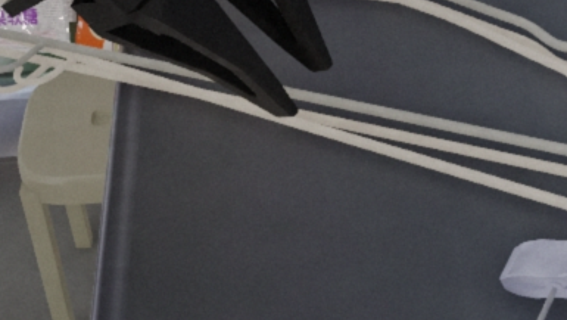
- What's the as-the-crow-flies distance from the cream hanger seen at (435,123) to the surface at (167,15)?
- Around 20.6 cm.
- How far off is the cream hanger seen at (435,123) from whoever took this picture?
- Around 48.6 cm.
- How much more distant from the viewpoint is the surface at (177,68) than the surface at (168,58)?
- Around 15.9 cm.
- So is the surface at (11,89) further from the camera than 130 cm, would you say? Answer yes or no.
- No.
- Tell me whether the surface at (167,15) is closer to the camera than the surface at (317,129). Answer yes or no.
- Yes.
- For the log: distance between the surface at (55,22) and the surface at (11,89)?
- Around 123.7 cm.
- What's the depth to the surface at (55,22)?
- Around 172.8 cm.
